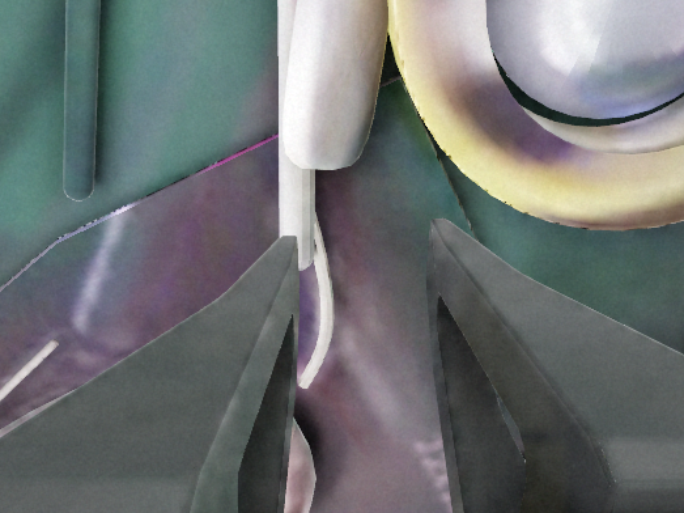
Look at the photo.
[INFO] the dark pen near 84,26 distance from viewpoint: 15 cm.
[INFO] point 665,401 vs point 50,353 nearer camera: Point 665,401.
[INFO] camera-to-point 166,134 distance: 16 cm.
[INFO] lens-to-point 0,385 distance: 19 cm.
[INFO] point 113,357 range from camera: 19 cm.
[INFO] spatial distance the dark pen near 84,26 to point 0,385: 10 cm.
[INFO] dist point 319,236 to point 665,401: 11 cm.
